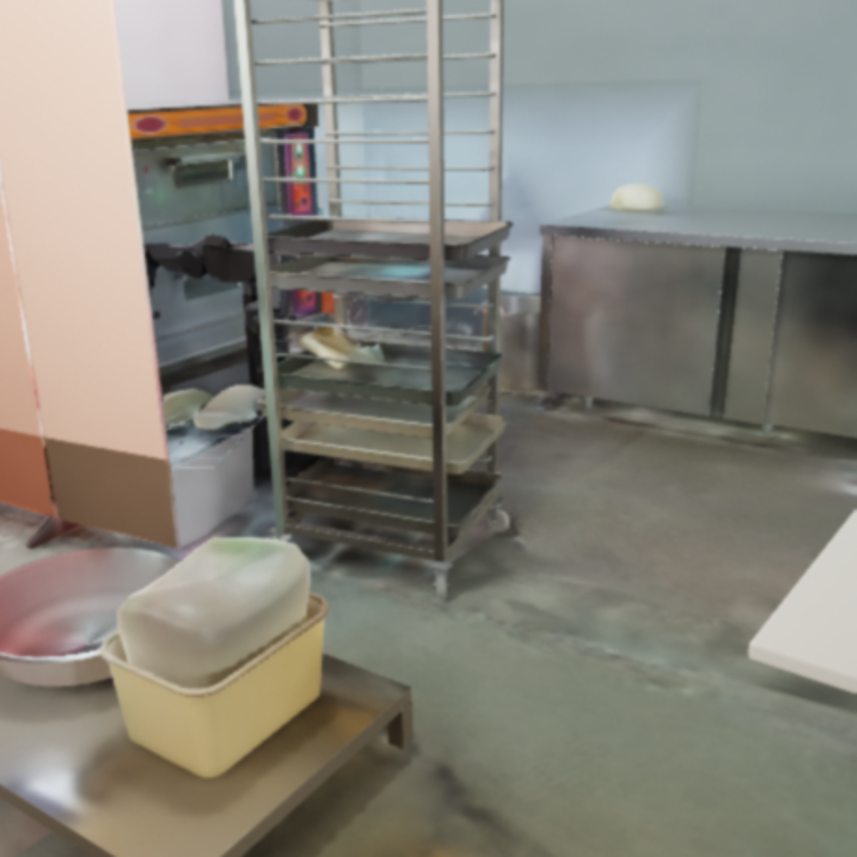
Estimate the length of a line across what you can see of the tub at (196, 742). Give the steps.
Physical size ≈ 40.0 cm
Opposite edges: (122, 712), (321, 672)
Size in pixels = √((321 - 122)² + (712 - 672)²) = 203 px
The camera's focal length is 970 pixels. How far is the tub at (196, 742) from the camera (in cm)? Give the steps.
Distance = focal length × physical size / size in pixels = 970 × 40.0 / 203 = 191.1 cm
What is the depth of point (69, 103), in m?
2.524
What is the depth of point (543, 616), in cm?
257.2
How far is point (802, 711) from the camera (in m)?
2.161
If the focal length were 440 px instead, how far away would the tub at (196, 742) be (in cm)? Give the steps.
Distance = focal length × physical size / size in pixels = 440 × 40.0 / 203 = 86.7 cm
